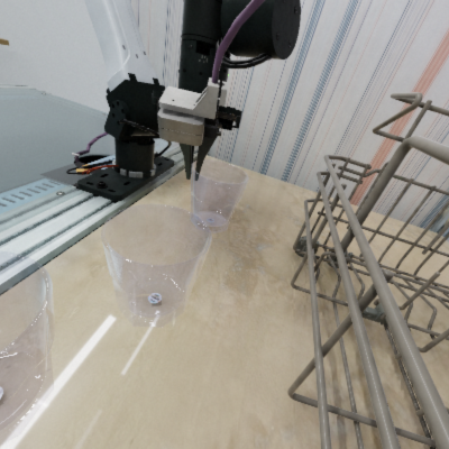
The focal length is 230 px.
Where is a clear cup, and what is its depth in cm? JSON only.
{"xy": [167, 249], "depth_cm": 24.0}
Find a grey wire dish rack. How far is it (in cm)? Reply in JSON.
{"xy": [440, 423], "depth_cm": 5.4}
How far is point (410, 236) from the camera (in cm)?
57.3
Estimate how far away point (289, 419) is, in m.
0.18
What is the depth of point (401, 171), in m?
0.65
